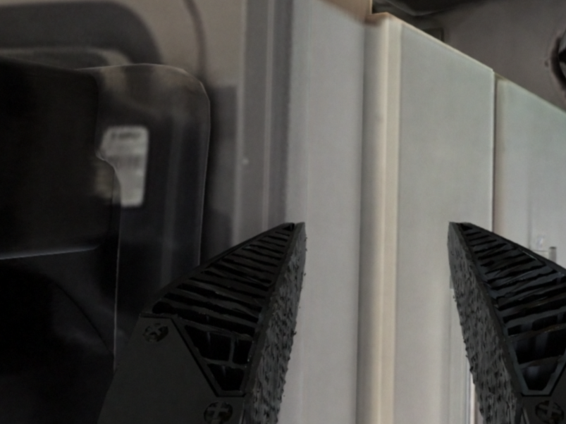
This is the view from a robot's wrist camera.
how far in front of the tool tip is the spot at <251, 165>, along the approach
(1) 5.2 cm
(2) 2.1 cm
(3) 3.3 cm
(3)
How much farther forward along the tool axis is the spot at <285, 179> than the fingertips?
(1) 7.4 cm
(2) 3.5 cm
(2)
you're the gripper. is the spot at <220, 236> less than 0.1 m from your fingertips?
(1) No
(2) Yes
(2)
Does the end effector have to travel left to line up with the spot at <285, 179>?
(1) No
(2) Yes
(2)
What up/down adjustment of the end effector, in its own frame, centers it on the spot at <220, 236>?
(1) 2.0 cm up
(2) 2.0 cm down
(2)
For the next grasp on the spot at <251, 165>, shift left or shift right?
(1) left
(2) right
(1)
